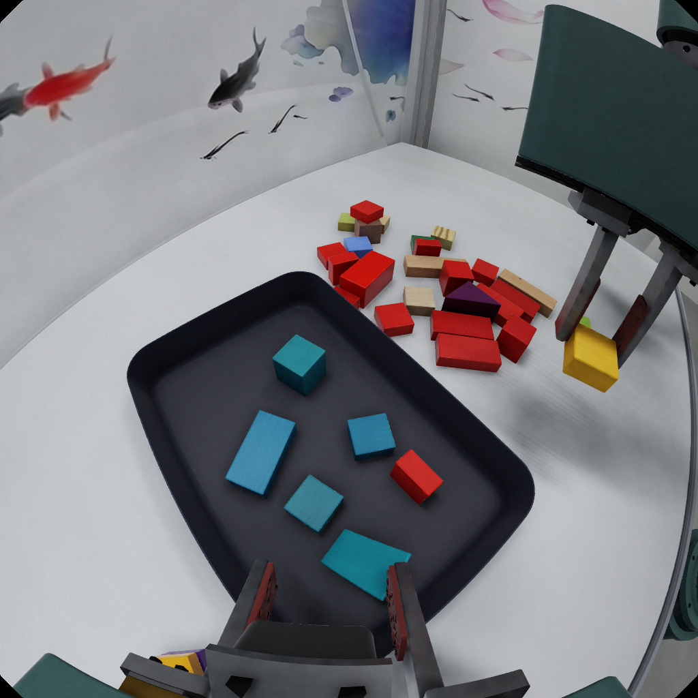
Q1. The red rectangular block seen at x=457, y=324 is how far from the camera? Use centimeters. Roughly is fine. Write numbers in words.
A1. thirty centimetres

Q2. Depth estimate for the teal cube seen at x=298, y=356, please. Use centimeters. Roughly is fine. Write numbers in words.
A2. twenty-four centimetres

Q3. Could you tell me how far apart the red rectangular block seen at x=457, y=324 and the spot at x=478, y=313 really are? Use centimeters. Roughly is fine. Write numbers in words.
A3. three centimetres

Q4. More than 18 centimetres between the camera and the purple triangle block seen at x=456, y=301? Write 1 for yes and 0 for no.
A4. 1

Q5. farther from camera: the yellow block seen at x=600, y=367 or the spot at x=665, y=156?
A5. the yellow block seen at x=600, y=367

